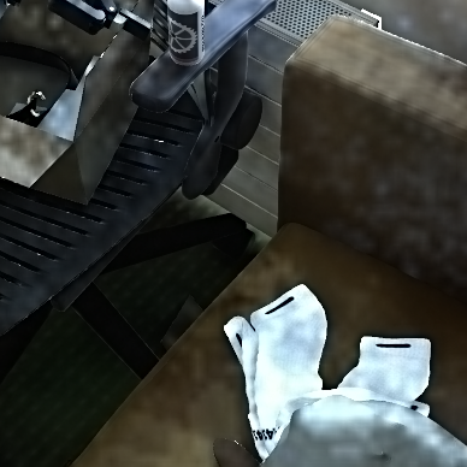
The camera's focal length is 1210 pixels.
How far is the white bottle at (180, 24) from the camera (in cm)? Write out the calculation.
Physical span ≈ 3.8 cm
Edge pixels: (168, 24), (204, 24)
Span in the image = 204 − 168 = 36 px
Depth = focal length × physical span / span in the image = 1210 × 3.8 / 36 = 127.7 cm
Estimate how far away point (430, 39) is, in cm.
153.3
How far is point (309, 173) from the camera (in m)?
1.477
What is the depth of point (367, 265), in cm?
148.5
